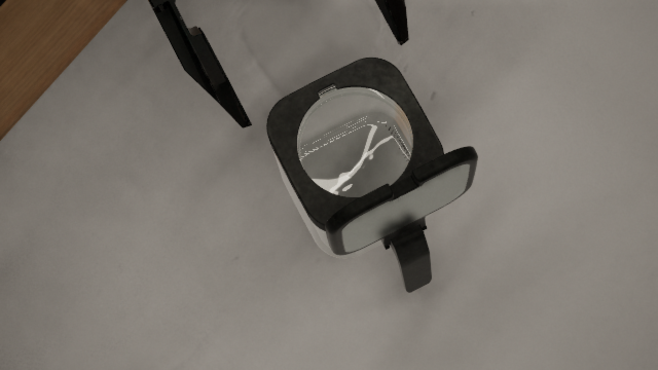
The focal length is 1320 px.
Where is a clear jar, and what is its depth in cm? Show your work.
Position in the image: (337, 153)
Opposite edges: (294, 91), (426, 228)
Span in pixels = √((426 − 294)² + (228 − 91)²) = 190 px
Physical span ≈ 9.5 cm
Depth = focal length × physical span ÷ span in pixels = 1320 × 9.5 ÷ 190 = 66.0 cm
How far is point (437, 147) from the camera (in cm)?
64.5
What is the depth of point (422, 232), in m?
0.634
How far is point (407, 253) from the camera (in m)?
0.641
